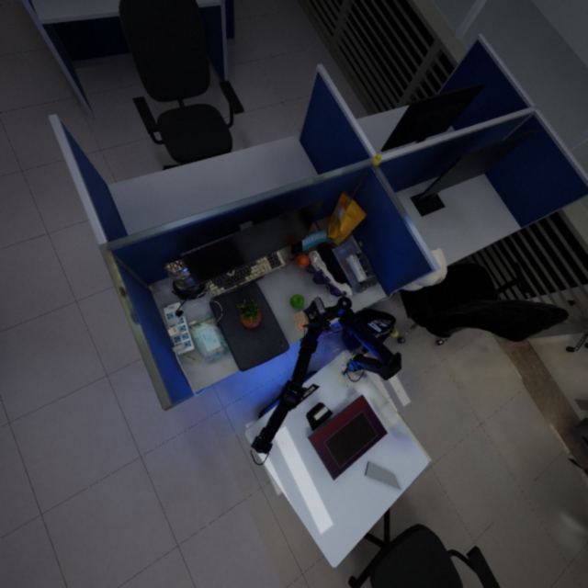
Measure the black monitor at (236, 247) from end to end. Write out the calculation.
Physical size: about 61.1 cm
Opposite edges: (187, 269), (317, 212)
Apparent size = sqrt((317 - 187)^2 + (269 - 212)^2) = 142 px
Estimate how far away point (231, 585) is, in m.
1.76
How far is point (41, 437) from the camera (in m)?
1.78
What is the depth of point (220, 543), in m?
1.81
